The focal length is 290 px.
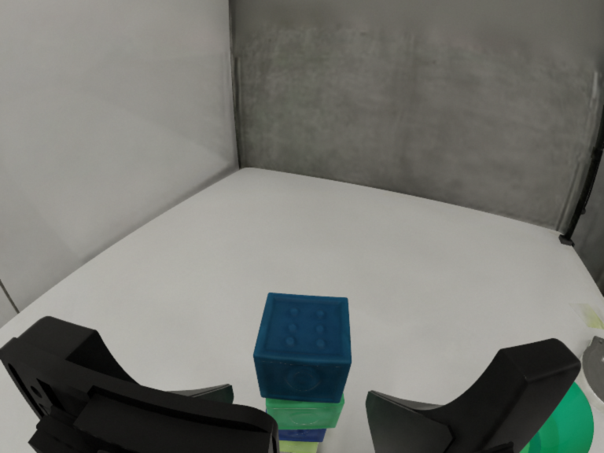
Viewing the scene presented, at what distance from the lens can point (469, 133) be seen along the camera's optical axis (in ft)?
2.404

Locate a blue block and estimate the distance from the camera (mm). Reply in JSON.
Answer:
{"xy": [309, 340], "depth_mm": 159}

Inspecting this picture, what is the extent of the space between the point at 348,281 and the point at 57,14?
78.4cm

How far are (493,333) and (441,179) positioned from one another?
558 millimetres

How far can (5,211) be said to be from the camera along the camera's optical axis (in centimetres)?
33.2

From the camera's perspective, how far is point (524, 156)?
26.81 inches

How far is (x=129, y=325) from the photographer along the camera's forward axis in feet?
1.326

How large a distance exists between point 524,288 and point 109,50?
103.9cm

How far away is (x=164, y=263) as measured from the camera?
557mm

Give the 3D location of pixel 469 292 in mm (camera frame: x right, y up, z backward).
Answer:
(326, -128, -493)

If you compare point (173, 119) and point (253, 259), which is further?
point (173, 119)

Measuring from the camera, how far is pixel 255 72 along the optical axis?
910mm

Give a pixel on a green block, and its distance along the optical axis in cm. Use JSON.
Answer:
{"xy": [308, 413], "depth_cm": 17.6}

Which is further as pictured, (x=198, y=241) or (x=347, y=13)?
(x=347, y=13)

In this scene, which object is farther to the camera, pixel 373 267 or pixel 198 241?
pixel 198 241

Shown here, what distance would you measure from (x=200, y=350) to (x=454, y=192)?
2.718ft

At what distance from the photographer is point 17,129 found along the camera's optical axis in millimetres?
323

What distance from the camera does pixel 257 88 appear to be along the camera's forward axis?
36.85 inches

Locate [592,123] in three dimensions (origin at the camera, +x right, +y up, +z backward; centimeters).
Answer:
(88.2, 31.4, -52.2)
